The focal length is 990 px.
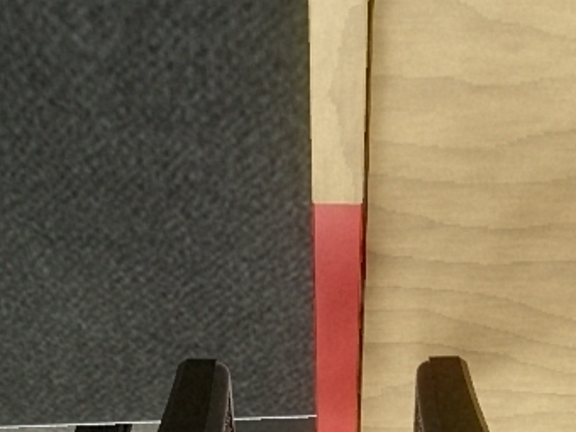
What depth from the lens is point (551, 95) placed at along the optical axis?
0.373 ft

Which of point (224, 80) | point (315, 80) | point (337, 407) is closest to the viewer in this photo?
point (315, 80)

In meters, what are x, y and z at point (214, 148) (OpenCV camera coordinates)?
(-0.017, -0.016, 0.232)

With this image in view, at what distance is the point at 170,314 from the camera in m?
0.269

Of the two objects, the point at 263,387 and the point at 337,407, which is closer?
the point at 337,407

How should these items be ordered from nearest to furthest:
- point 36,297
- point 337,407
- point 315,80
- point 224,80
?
1. point 315,80
2. point 337,407
3. point 224,80
4. point 36,297

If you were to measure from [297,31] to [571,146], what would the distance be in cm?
10.4

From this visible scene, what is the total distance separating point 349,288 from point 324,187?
0.017 metres

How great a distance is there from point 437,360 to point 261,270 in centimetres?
13.1

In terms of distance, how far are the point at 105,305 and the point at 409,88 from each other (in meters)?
0.170

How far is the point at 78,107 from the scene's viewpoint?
0.227 m

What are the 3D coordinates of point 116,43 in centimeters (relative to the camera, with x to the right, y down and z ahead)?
(-3.7, -3.7, 21.6)

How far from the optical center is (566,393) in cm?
14.7

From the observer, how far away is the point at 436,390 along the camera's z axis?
0.123m

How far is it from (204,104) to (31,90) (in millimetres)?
38

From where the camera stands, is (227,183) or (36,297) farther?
(36,297)

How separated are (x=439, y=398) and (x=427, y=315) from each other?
18 mm

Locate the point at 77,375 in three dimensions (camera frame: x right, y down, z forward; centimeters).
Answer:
(-6.1, 4.6, 28.6)

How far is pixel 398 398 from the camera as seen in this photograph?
149 millimetres

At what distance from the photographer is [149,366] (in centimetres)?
28.3

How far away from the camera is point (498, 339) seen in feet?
0.459

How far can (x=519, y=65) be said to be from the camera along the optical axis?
0.365ft
